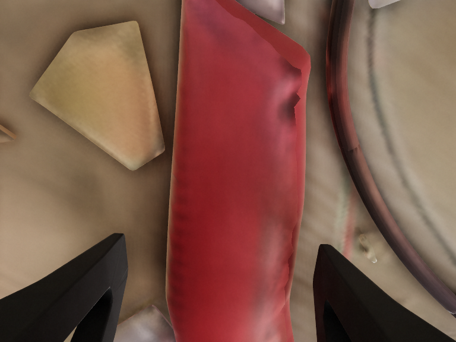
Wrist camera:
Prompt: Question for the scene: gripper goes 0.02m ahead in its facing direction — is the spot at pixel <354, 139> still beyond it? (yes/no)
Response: No.

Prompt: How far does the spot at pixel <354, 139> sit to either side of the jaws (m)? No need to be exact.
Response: Right by 0.03m.

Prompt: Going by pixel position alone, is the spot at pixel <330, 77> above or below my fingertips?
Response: Above.

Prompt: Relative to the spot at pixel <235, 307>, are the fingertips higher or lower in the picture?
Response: Higher.

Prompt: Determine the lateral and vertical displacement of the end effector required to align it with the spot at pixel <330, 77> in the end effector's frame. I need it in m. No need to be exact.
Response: Right by 0.03m / up by 0.05m.

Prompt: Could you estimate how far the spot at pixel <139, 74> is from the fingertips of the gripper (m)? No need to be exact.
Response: Approximately 0.05m.

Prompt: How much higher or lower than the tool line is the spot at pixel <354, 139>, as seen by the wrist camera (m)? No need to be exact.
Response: Up by 0.03m.

